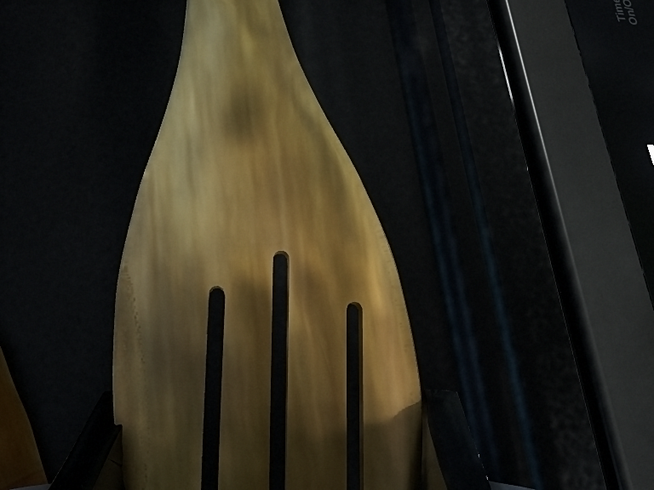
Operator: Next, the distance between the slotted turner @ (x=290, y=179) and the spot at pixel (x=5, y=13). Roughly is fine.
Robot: The vector from the slotted turner @ (x=290, y=179) to the spot at pixel (x=5, y=13) has a length of 16 centimeters.
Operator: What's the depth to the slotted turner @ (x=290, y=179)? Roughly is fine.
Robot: The estimated depth of the slotted turner @ (x=290, y=179) from the camera is 14 centimeters.
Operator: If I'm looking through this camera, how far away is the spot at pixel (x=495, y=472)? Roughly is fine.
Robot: Relative to the camera, the spot at pixel (x=495, y=472) sits at a depth of 19 centimeters.
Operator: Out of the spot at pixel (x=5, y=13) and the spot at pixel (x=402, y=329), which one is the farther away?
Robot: Measured from the camera, the farther of the spot at pixel (x=5, y=13) and the spot at pixel (x=402, y=329) is the spot at pixel (x=5, y=13).
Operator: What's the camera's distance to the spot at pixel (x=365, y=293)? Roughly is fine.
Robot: The depth of the spot at pixel (x=365, y=293) is 14 centimeters.
